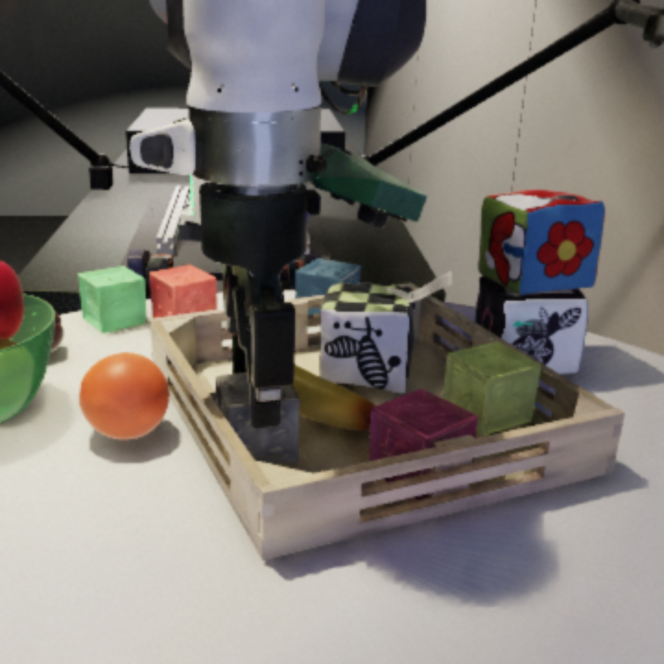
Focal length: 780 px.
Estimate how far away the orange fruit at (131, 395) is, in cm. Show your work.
Real span: about 6.9 cm
Edges: (79, 395), (169, 395)
Span in pixels = 169 - 79 = 90 px
Distance = focal length * real span / span in pixels = 780 * 6.9 / 90 = 59.8 cm
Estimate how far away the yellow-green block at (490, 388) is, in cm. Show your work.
Real span: about 7.3 cm
Edges: (444, 384), (536, 392)
Span in pixels = sqrt((536 - 444)^2 + (392 - 384)^2) = 92 px
Distance = focal length * real span / span in pixels = 780 * 7.3 / 92 = 61.9 cm
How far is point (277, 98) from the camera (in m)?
0.468
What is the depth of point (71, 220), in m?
1.380
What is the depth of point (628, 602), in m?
0.457
